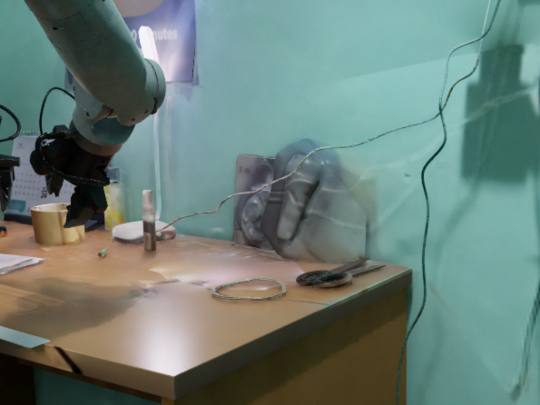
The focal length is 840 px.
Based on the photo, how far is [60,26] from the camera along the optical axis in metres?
0.913

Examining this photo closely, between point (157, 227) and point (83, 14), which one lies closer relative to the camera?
point (83, 14)

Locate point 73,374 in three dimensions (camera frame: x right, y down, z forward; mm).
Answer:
(-425, 371, 1837)

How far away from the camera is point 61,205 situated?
165.4cm

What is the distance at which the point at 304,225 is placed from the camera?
143.1 centimetres

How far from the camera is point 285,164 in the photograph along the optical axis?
1.457 m

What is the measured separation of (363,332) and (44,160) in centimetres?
53.0

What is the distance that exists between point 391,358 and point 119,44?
0.687 metres

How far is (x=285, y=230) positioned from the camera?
1.422m

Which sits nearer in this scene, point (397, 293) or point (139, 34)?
point (397, 293)

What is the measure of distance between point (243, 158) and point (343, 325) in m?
0.437

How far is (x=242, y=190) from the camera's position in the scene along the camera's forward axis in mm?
1541

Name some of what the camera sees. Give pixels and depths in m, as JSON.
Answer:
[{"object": "grey plastic package", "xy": [310, 206], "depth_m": 1.434}, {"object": "black scissors", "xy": [323, 281], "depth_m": 1.267}, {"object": "white desk lamp", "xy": [120, 235], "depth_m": 1.583}, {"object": "small spray bottle", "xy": [152, 242], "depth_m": 1.519}]

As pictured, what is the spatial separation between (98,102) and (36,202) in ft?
2.604

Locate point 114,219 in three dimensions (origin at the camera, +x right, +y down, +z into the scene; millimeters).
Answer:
(-311, 34, 1705)

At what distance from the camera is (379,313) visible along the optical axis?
4.286 ft

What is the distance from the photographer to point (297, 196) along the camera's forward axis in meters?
1.424

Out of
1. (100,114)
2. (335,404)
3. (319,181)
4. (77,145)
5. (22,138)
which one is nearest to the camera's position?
(100,114)
